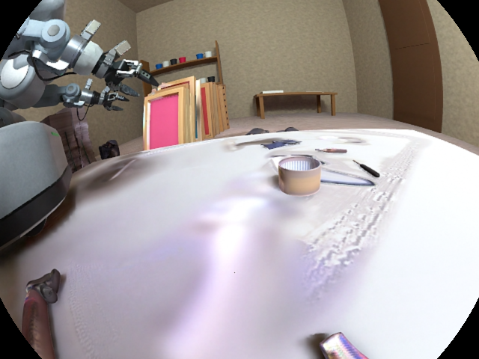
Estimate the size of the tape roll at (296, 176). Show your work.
Physical size ≈ 8.0 cm
Edges: (278, 176), (321, 176)
Size in pixels = 321 - 278 = 43 px
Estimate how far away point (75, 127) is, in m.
0.895
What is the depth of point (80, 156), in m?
0.956
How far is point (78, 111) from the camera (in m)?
0.909
